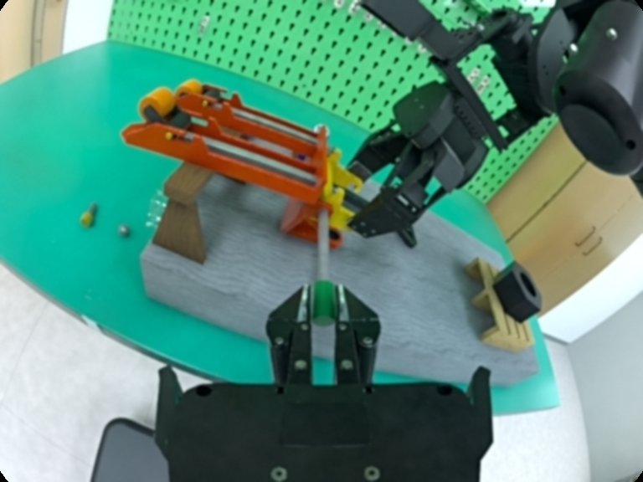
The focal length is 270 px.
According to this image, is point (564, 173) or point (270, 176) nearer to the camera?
point (270, 176)

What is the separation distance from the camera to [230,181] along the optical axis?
0.318 metres

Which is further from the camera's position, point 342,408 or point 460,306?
point 460,306

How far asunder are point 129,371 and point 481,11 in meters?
1.734

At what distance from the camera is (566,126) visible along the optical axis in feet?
0.371

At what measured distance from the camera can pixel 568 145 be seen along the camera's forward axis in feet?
2.564

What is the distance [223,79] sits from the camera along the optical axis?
717 mm

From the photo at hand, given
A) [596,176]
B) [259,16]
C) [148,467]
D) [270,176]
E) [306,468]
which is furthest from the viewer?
[596,176]

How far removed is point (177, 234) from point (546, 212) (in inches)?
50.72

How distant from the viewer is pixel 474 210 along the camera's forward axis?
92.5 cm

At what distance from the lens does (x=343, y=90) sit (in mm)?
823

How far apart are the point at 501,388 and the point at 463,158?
18.47 inches

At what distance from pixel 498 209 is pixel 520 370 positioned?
1020 millimetres

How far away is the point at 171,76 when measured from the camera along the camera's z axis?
609 mm

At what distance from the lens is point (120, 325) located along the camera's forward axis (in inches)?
8.79

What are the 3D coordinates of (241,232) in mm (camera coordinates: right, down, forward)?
(-83, -9, 276)

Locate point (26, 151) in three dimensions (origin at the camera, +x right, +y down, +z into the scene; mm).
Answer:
(-524, -160, 257)
